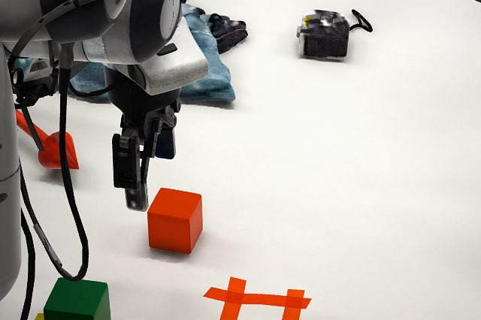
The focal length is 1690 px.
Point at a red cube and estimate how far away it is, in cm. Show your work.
Position in the image: (172, 224)
Opposite edges: (169, 251), (180, 190)
Apparent size = √((180 − 169)² + (251 − 190)²) = 62 px
Actual size ≈ 7.0 cm
Depth = focal length × actual size ÷ apparent size = 1690 × 7.0 ÷ 62 = 190.8 cm
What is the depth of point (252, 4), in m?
2.325
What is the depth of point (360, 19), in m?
2.292
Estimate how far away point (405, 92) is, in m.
2.152
